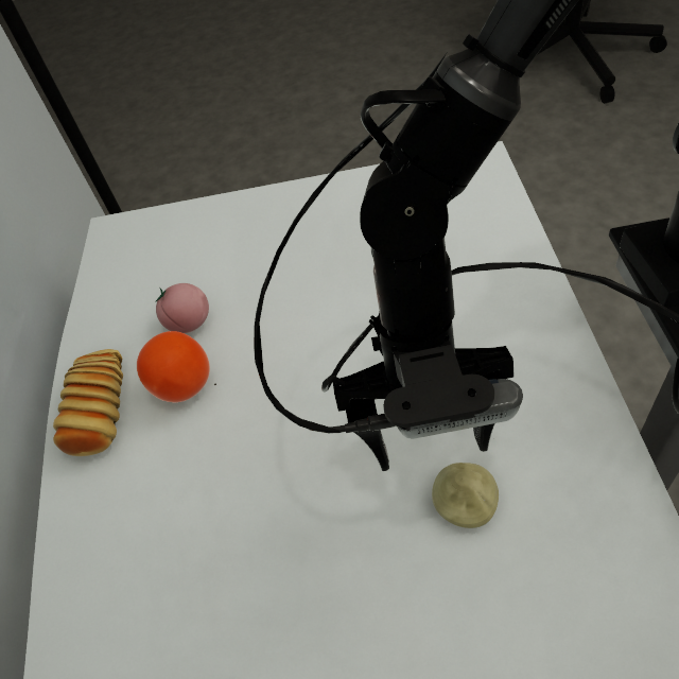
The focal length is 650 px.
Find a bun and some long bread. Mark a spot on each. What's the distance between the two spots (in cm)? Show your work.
Bun: pixel (459, 484), depth ≈ 58.0 cm
Long bread: pixel (93, 432), depth ≈ 67.6 cm
Gap in the image plane ≈ 36.5 cm
Depth gap = 67.6 − 58.0 = 9.6 cm
Distance = √(gap in the image plane² + depth gap²) = √(36.5² + 9.6²) = 37.7 cm
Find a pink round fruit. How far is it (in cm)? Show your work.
Position in the image: (183, 313)
Opposite edges: (156, 308), (209, 308)
Apparent size = 209 − 156 = 53 px
Actual size ≈ 6.1 cm
Depth = focal length × actual size / apparent size = 650 × 6.1 / 53 = 74.8 cm
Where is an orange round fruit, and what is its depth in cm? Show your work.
Position in the image: (162, 359)
Opposite edges: (148, 341), (198, 392)
Apparent size = √((198 − 148)² + (392 − 341)²) = 71 px
Actual size ≈ 7.7 cm
Depth = focal length × actual size / apparent size = 650 × 7.7 / 71 = 70.5 cm
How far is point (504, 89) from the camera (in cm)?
38.4
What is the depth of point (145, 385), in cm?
69.5
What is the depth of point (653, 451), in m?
0.716
